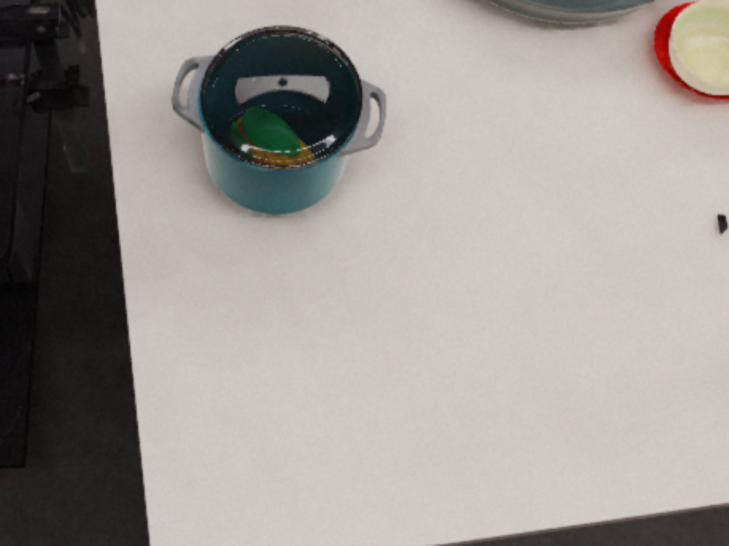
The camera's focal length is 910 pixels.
The surface at (26, 234) and the surface at (671, 451): which one is nearer to the camera? surface at (671, 451)
How far is the teal pot at (289, 184) from where the picture was taken, in centimetres? 62.6
In this picture, how far from the camera is the surface at (693, 346), in centimetres? 68.6
Tell me the distance from the viewpoint to the surface at (632, 232). I need it in centimetres. 71.6
